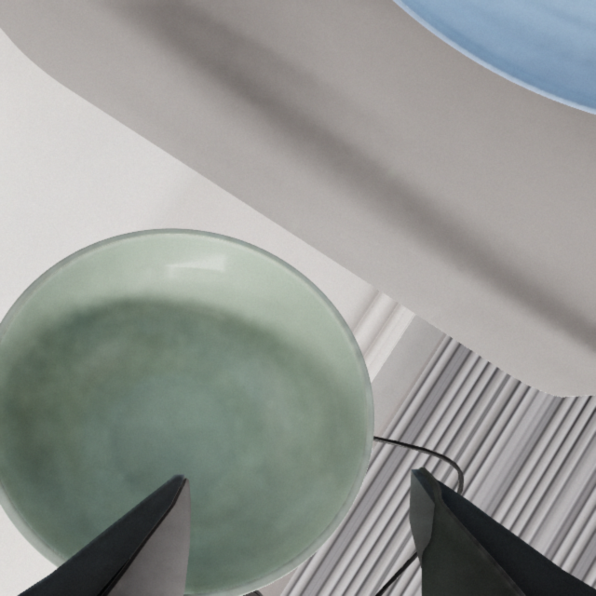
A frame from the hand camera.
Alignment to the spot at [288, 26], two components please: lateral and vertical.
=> 0mm to the left and 106mm up, then it's aligned.
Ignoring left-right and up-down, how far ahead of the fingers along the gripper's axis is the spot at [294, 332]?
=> Close to 157mm.
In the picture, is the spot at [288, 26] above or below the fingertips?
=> The spot at [288, 26] appears above the fingertips in the picture.
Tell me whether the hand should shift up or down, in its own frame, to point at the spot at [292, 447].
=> To aim directly at the spot at [292, 447], the end effector must shift, in its own frame, down.
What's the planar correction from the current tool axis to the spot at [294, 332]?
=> In the gripper frame, pointing the fingers straight at the spot at [294, 332] calls for a shift of 1mm to the right and 23mm down.
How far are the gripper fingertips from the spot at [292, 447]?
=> My estimate: 153mm.
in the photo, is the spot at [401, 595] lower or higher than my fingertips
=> The spot at [401, 595] is lower in the photo.
